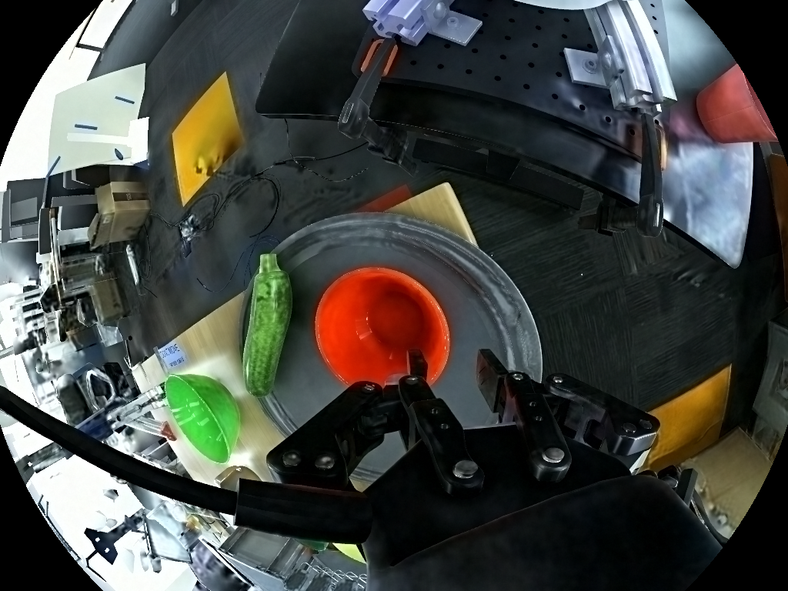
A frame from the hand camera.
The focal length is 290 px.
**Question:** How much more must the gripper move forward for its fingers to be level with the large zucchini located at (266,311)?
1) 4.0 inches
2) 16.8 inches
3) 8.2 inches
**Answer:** 1

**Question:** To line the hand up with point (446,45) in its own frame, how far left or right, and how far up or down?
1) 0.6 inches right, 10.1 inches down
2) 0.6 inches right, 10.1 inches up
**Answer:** 2

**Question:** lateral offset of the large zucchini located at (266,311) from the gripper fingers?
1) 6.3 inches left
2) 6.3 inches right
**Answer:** 1

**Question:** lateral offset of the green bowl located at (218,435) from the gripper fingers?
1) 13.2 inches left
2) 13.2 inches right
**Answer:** 1

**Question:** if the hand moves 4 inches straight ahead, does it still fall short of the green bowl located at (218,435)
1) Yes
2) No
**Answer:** 1

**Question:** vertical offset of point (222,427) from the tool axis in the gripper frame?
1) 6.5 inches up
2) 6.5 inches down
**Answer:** 2

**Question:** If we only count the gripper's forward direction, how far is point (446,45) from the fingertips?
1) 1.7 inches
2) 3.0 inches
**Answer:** 2

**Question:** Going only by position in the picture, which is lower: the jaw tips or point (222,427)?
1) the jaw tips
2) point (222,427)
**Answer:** 2

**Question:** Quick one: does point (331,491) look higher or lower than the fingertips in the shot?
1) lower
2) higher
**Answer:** 1

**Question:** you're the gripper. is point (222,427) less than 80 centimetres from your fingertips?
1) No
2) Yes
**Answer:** 2

